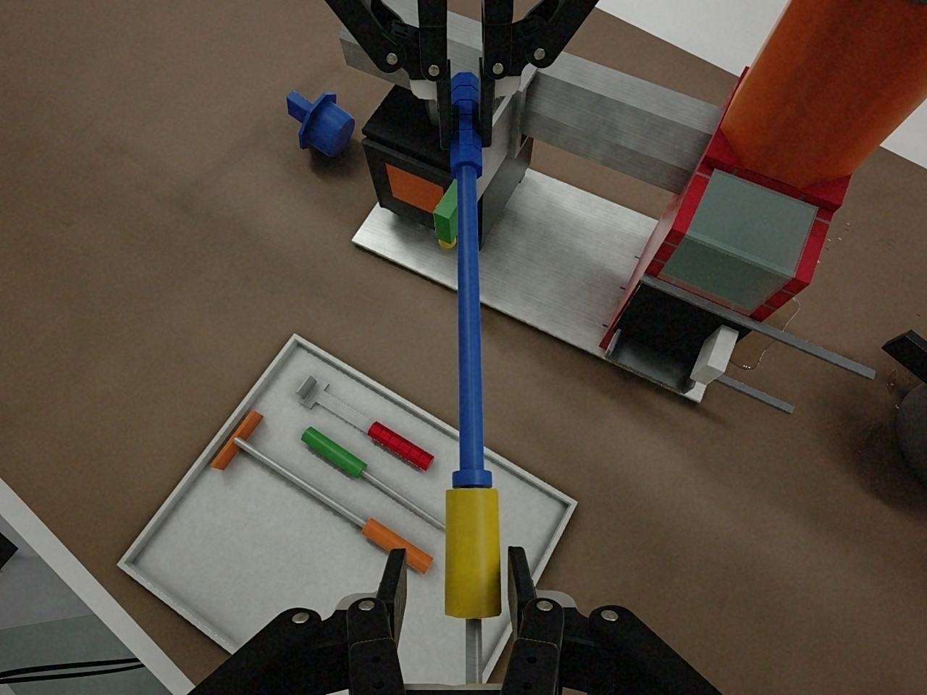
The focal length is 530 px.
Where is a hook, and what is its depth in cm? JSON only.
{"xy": [351, 464], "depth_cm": 43.8}
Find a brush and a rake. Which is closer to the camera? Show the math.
Brush: at (476, 515), depth ≈ 19.4 cm
Rake: at (386, 538), depth ≈ 41.5 cm
Compare the depths: 19.4 < 41.5
Closer: brush
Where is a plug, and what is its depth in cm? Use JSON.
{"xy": [326, 116], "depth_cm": 53.0}
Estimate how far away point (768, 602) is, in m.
0.412
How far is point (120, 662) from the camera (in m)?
0.694
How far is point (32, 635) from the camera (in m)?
1.091
